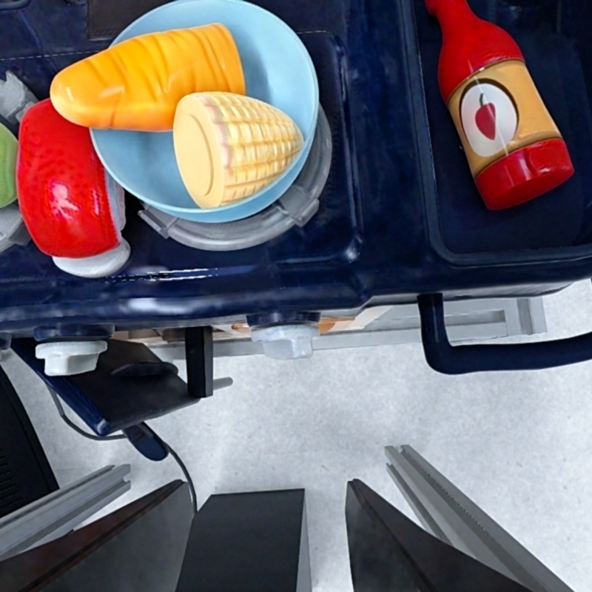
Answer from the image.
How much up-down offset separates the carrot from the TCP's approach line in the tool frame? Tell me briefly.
8.3 centimetres up.
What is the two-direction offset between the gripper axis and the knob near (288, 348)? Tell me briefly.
You'd move 0.3 centimetres right and 1.4 centimetres down.
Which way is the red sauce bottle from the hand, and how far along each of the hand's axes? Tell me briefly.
It's 8.1 centimetres right, 6.2 centimetres up and 10.9 centimetres forward.
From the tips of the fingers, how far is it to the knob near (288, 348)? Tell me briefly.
Around 7.4 centimetres, I'd say.
